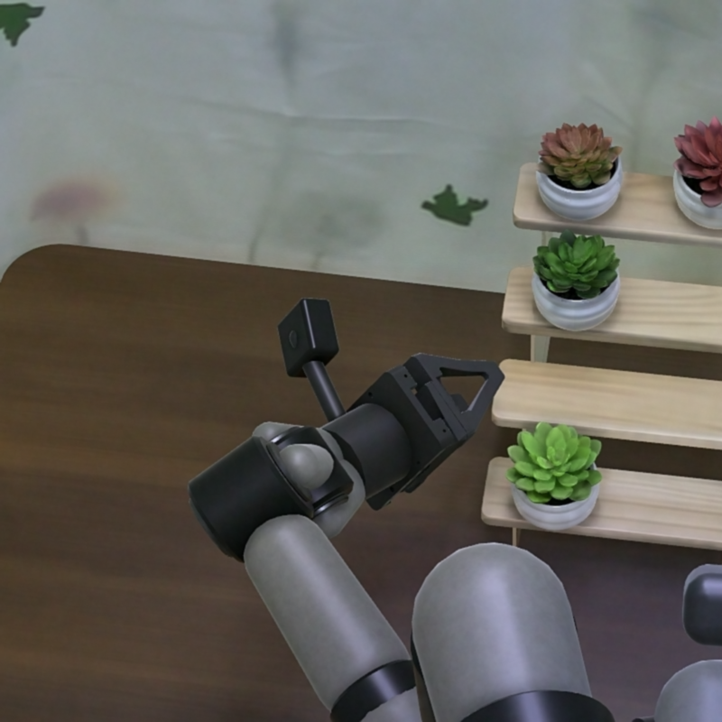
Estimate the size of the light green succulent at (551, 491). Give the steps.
Real size ≈ 7.4 cm
Opposite edges: (549, 529), (557, 426)
Size in the image = √((557 - 549)² + (529 - 426)²) = 103 px
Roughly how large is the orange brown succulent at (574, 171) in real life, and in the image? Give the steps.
Real size ≈ 6.1 cm
Opposite edges: (536, 171), (622, 171)
Size in the image = 622 - 536 = 86 px
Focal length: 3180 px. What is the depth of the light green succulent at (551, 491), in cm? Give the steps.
Depth = focal length · real size / size in the image = 3180 · 7.4 / 103 = 228.5 cm
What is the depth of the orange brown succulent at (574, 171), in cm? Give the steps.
Depth = focal length · real size / size in the image = 3180 · 6.1 / 86 = 225.6 cm
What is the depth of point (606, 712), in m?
1.60
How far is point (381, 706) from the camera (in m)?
1.92
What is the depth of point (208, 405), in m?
2.38
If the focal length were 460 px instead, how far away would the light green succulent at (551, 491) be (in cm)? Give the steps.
Depth = focal length · real size / size in the image = 460 · 7.4 / 103 = 33.0 cm
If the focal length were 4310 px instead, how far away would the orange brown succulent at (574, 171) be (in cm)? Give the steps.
Depth = focal length · real size / size in the image = 4310 · 6.1 / 86 = 305.7 cm
